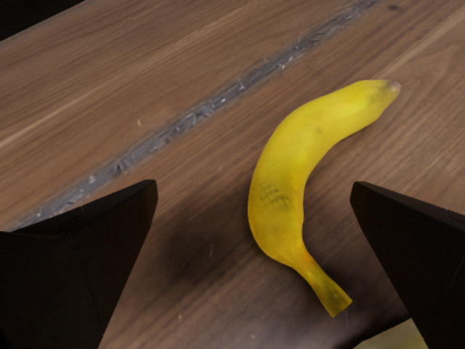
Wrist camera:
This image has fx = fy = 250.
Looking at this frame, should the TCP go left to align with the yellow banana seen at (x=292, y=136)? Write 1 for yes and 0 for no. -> 0
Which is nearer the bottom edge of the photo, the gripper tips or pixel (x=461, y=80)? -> The gripper tips are closer to the bottom edge than pixel (x=461, y=80).
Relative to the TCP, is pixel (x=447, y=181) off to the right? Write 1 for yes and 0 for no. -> 1
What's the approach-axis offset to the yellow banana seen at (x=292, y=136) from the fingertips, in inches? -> Around 2 in to go.
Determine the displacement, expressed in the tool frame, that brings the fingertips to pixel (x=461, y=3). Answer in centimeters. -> In the gripper frame, the offset from the fingertips to pixel (x=461, y=3) is 22 cm to the right, 11 cm up and 21 cm forward.
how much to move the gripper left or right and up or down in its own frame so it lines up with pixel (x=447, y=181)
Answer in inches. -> The gripper should go 5 in to the right and 1 in down.
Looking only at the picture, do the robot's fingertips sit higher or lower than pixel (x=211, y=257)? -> The robot's fingertips are higher in the picture.
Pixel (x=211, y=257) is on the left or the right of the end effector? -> Left, I think.
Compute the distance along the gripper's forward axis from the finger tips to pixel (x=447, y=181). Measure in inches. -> Still 2 in.
